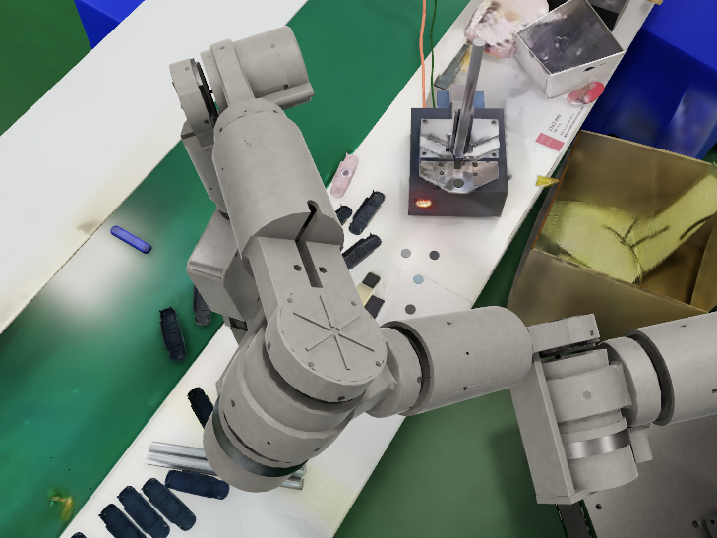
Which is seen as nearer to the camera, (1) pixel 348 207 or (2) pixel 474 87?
(2) pixel 474 87

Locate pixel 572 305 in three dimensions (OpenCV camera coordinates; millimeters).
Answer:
(490, 83, 1466)

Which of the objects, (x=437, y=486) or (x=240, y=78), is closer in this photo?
(x=240, y=78)

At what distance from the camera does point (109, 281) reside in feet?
3.333

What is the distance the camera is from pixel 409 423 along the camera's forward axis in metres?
1.560

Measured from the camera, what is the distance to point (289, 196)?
413mm

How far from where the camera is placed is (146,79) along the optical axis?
3.963 feet

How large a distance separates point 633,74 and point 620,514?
1084mm

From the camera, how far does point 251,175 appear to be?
1.408 ft

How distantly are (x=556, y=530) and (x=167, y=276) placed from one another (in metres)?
1.038

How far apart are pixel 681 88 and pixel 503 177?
2.778 feet

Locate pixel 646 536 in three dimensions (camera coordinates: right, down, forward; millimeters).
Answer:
(469, 436, 1045)

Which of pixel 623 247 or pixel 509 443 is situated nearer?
pixel 509 443

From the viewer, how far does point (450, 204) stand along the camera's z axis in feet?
3.273

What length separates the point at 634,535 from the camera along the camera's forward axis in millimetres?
1046

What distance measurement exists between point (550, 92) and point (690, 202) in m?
0.640

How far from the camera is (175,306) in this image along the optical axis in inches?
39.02
